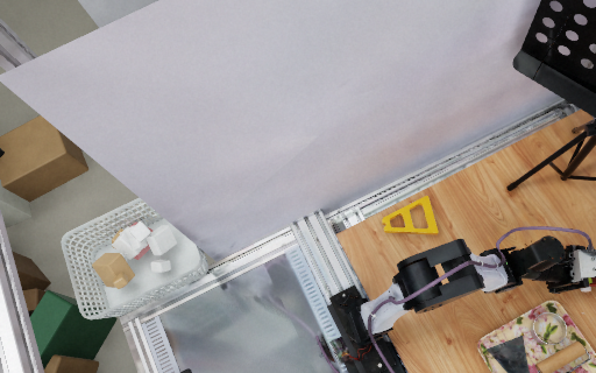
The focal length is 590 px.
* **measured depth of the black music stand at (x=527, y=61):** 1.08 metres
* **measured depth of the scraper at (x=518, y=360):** 1.31 metres
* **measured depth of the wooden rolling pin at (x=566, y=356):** 1.27 metres
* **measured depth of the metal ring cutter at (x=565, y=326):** 1.29 metres
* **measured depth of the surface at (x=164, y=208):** 1.12 metres
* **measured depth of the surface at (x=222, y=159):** 1.05 metres
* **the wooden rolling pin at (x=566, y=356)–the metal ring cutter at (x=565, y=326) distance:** 0.06 metres
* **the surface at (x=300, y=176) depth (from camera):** 1.27 metres
